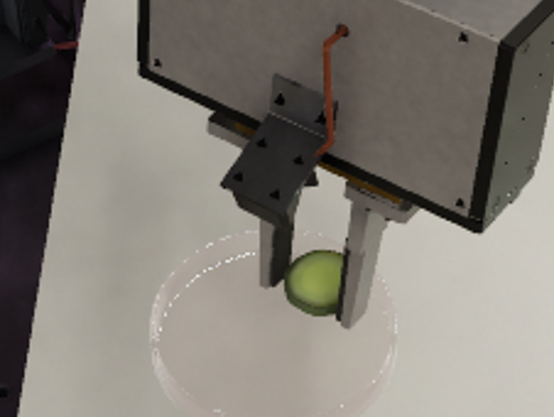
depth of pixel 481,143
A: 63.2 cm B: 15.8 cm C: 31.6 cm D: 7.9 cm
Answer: A: 63.2 cm
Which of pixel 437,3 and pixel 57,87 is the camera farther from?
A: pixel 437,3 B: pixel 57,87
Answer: B: pixel 57,87
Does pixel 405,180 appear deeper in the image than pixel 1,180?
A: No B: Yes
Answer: A: No
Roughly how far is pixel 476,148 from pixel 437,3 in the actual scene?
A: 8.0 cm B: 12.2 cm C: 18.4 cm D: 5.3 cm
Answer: D: 5.3 cm
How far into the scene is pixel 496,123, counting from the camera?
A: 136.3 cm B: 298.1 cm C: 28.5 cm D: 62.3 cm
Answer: D: 62.3 cm
